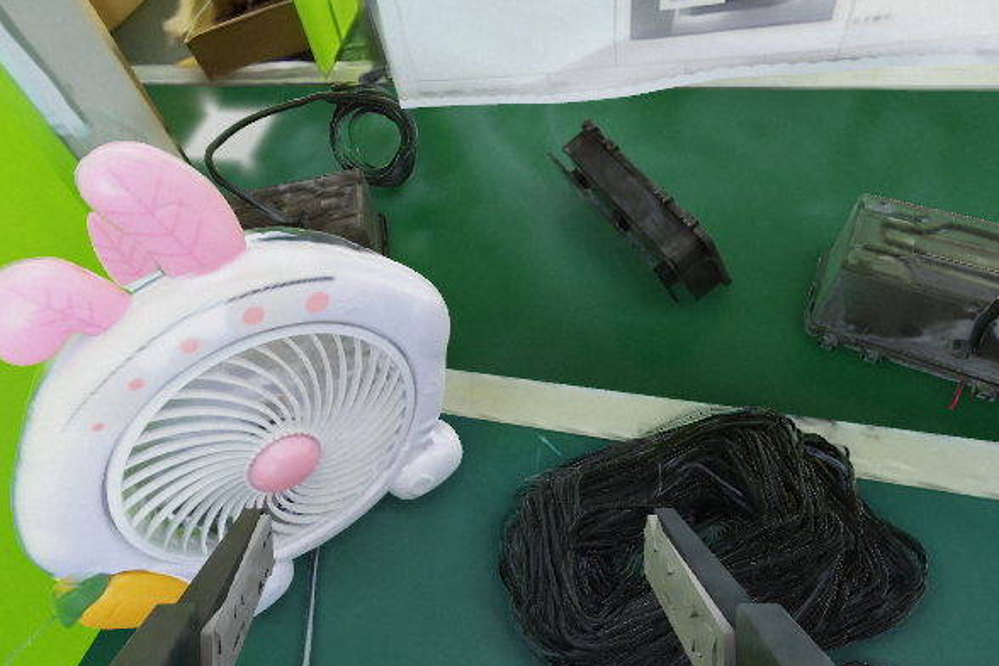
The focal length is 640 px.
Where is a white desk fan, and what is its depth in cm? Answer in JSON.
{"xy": [350, 340], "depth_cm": 40.5}
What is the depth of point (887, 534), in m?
0.397
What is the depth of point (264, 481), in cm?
36.9
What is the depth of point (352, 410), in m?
0.395
